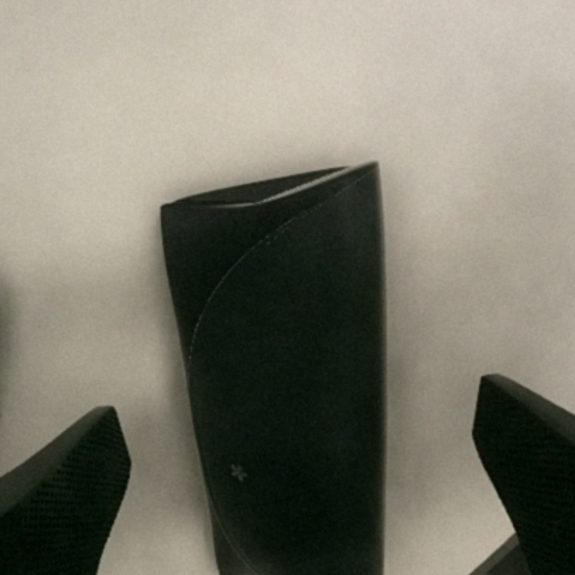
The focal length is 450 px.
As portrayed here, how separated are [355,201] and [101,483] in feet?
0.315

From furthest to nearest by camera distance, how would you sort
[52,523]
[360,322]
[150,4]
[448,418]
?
[448,418]
[150,4]
[360,322]
[52,523]

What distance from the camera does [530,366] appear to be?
0.538 feet

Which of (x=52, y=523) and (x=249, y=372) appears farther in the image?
(x=249, y=372)

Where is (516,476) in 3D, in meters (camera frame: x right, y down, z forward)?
(0.056, 0.045, 0.093)

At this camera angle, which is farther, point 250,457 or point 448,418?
point 448,418

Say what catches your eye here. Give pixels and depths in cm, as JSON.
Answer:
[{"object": "black case", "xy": [281, 490], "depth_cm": 12.8}]

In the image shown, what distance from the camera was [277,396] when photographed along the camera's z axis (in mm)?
122

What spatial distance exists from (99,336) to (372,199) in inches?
4.42

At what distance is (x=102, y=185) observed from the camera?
152 millimetres

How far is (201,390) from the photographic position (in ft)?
0.434

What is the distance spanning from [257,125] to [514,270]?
0.355ft

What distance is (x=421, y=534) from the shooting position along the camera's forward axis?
7.00 inches

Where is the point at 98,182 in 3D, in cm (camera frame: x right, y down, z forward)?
(-6.8, -3.9, 15.2)

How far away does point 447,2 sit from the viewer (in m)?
0.140

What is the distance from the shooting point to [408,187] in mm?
153

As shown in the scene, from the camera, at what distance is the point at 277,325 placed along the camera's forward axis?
0.120 meters

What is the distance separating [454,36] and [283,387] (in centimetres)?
13.8
